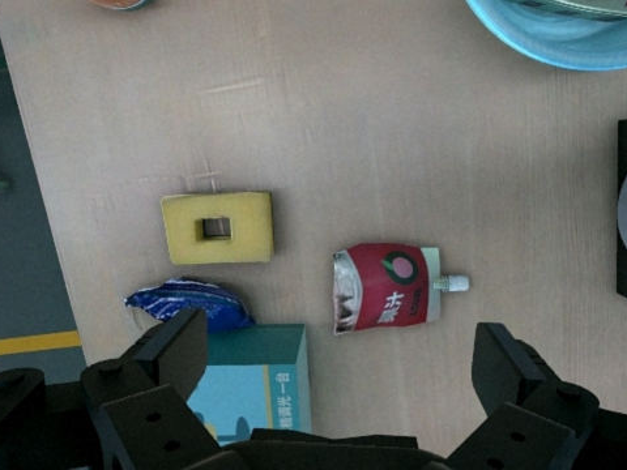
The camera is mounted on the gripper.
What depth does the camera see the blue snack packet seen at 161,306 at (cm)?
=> roughly 46.1 cm
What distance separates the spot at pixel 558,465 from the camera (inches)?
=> roughly 2.9 in
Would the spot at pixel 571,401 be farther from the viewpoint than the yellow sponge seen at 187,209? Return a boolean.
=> false
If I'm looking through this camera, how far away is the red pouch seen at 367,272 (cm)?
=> roughly 44.1 cm
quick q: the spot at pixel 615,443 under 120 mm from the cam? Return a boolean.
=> true
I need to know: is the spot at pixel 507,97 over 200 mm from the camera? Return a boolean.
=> true
